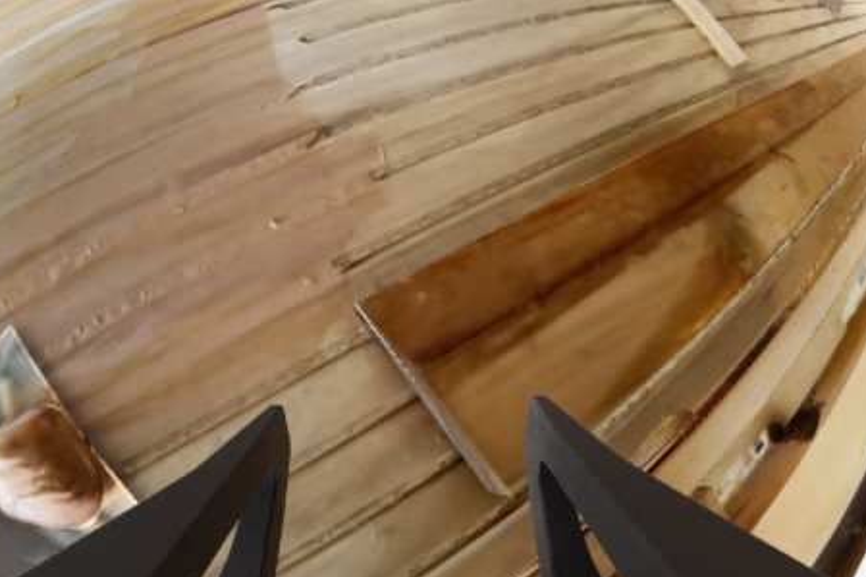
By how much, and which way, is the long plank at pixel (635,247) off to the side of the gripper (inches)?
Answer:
right by 4.1 inches
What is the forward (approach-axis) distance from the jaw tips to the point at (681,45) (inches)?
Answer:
11.3 inches
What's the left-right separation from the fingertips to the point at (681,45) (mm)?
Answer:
right by 207 millimeters
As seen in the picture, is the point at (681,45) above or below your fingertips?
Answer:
above
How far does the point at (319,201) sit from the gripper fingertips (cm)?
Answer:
12.8 centimeters
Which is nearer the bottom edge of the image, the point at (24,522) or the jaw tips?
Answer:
the point at (24,522)
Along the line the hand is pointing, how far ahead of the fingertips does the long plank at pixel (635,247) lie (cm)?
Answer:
11.4 centimeters
